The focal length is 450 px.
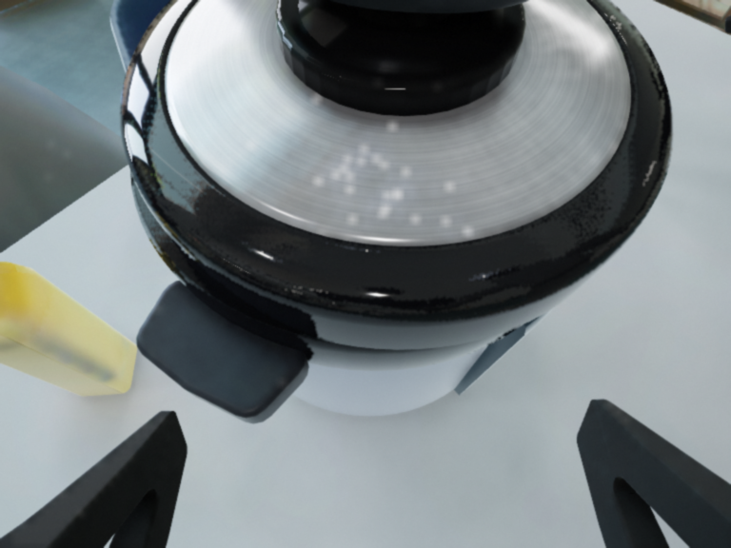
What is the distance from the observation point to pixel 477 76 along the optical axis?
162mm

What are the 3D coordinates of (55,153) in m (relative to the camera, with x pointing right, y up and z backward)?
(-0.478, 0.186, -0.691)

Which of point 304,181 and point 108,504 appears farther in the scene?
point 304,181

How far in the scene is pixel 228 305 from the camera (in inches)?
7.38

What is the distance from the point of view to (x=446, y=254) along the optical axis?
0.152 meters

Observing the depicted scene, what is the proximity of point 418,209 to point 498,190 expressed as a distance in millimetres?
30

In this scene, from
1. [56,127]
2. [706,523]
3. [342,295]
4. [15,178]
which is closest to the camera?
[706,523]

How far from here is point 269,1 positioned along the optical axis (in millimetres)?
202

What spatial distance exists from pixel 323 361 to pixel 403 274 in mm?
72

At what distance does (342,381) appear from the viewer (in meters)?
0.258

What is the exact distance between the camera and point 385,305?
149 millimetres

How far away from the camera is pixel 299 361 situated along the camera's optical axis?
0.628 ft

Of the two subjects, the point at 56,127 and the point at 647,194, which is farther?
the point at 56,127

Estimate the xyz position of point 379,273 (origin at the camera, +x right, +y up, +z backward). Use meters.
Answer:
(0.005, 0.000, -0.149)

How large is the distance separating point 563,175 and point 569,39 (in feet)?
0.244

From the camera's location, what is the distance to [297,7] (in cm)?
17.8

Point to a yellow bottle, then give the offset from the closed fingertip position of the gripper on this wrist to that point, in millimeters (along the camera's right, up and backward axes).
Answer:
[35,336], offset (-197, -3, -162)

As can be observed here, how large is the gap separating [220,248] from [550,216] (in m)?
0.117
